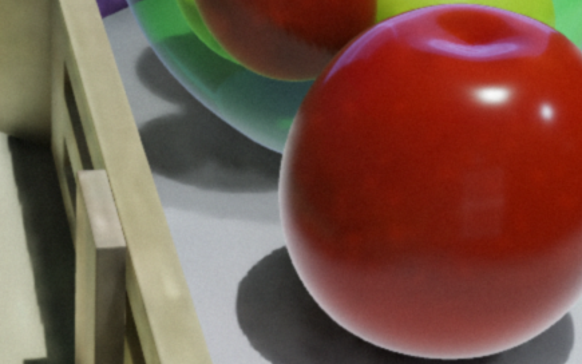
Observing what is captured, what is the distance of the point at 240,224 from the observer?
456 mm

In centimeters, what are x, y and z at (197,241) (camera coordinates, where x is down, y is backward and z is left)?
(1.4, -44.7, 2.3)

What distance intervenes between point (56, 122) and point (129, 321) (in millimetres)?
115

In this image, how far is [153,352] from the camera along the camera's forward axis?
313 mm

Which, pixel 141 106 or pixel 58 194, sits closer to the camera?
pixel 58 194

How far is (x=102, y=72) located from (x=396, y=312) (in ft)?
0.273

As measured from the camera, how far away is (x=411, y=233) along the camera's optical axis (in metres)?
0.371

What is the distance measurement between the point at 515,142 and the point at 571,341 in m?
0.069

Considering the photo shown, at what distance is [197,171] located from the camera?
1.570 feet

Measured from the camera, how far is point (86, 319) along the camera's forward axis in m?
0.359

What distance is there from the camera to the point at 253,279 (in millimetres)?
433

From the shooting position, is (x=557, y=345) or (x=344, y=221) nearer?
(x=344, y=221)

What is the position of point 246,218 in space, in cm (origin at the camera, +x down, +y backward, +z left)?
(0.9, -45.8, 1.1)

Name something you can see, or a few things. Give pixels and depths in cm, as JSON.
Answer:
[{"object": "red toy tomato", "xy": [468, 241], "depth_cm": 36.9}]

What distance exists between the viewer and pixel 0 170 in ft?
1.510

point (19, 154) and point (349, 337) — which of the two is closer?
point (349, 337)

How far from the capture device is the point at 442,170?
368mm
